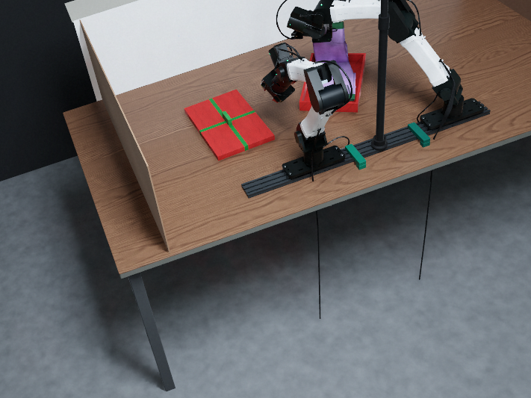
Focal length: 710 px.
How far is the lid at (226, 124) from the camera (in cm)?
262.7
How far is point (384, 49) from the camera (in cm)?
208.6
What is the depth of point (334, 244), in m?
3.08
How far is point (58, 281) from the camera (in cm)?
320.9
